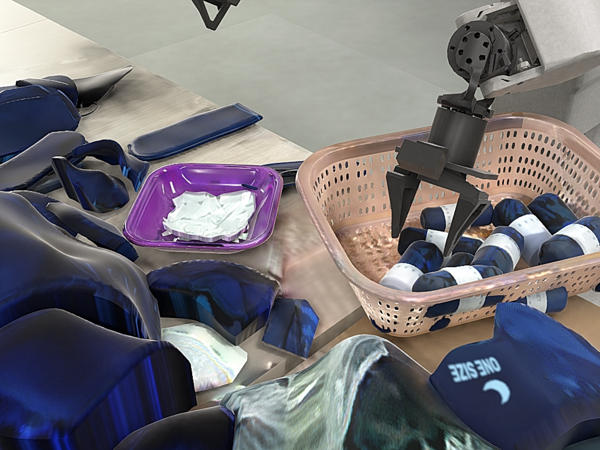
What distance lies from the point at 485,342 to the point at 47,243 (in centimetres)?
43.9

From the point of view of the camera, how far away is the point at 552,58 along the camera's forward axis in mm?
783

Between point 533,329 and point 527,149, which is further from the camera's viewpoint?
point 527,149

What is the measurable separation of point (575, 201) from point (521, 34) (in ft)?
0.774

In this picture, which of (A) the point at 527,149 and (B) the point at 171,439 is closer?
(B) the point at 171,439

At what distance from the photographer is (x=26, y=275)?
673mm

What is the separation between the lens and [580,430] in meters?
0.595

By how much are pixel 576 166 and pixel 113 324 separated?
60.0 centimetres

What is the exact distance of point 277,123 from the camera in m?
2.769

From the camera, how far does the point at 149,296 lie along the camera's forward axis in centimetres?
82.9

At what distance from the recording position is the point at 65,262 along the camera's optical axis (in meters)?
0.720

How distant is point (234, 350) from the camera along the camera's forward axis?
2.648 ft

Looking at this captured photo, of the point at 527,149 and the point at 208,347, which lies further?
the point at 527,149

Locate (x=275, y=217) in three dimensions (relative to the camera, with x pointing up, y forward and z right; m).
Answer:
(0.010, 0.946, -0.031)

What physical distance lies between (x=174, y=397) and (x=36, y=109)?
2.136ft

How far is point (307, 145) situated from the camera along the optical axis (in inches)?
103.73

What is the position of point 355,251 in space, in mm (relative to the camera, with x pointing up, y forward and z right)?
(-33, 940, 70)
